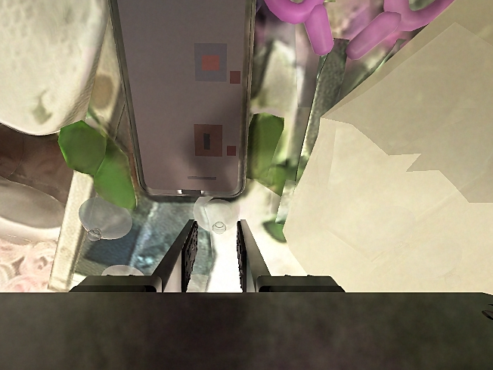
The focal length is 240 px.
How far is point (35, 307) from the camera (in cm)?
6.2
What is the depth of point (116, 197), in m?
0.180
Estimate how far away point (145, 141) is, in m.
0.155
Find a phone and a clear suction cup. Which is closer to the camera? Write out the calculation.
Phone: at (199, 149), depth: about 15.6 cm
Clear suction cup: at (219, 215), depth: about 17.7 cm
Depths: 15.6 < 17.7
Answer: phone
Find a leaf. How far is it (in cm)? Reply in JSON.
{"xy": [85, 141], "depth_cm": 15.6}
